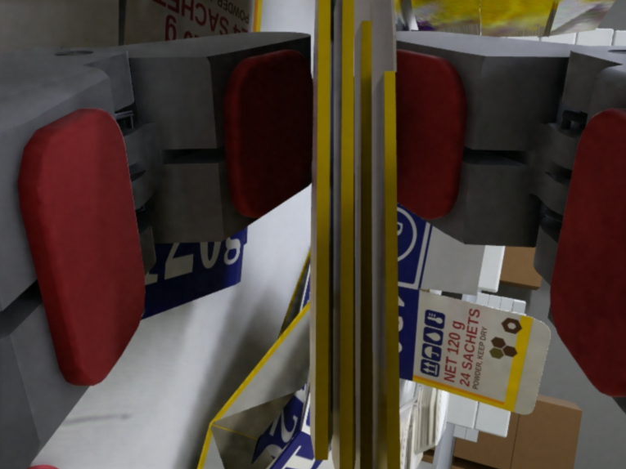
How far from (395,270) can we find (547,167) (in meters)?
0.037

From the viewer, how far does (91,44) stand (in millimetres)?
159

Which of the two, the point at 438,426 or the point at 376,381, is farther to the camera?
the point at 438,426

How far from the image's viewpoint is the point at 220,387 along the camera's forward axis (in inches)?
11.61

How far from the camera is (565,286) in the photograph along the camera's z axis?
0.074 metres

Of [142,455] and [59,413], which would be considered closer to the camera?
[59,413]

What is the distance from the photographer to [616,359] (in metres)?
0.061

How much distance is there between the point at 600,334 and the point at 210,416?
25.4 cm

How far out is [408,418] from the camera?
2.414ft

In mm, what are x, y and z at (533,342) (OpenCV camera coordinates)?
(160, 79, 410)

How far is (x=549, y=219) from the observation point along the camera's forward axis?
3.96 inches

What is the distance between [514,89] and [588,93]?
0.56 inches

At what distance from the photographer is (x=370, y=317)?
0.082m

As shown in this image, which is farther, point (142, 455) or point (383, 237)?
point (142, 455)

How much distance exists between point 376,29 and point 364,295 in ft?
0.170

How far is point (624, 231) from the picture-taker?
0.195ft

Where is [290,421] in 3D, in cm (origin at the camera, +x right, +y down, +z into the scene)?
(-1.5, 12.5, 37.7)

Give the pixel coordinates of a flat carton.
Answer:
(321, 392)
